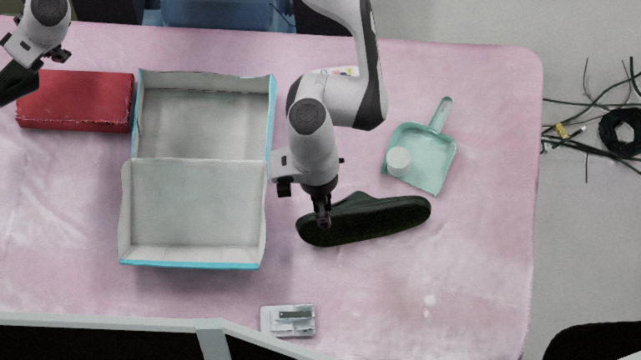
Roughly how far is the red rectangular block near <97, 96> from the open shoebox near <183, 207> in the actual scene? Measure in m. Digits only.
0.31
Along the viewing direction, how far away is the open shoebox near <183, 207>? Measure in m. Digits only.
4.55
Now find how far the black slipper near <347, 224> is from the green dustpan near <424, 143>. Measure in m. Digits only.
0.26
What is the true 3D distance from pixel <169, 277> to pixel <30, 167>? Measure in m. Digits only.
0.38
